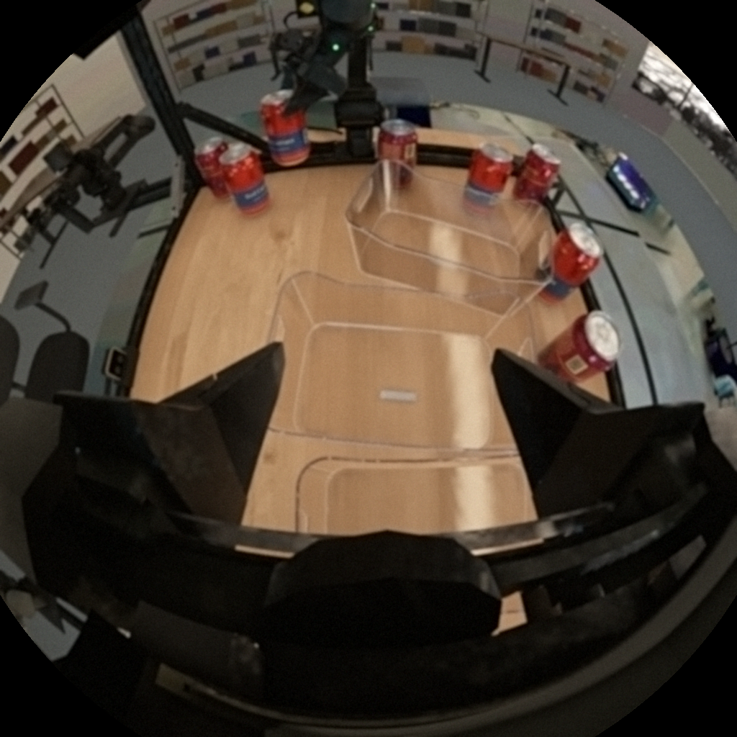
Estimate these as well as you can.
lateral correction for the clear plastic bin at 462,240: Right
the red soda can at 285,145 lateral side vs the fingertips: Left
remaining stroke from the gripper tips to the clear plastic bin at 462,240: 36.5 cm
forward distance from fingertips along the approach axis to the red soda can at 285,145: 39.2 cm
jaw tips to the spot at pixel 275,116 forward along the gripper's pointing direction: 35.8 cm
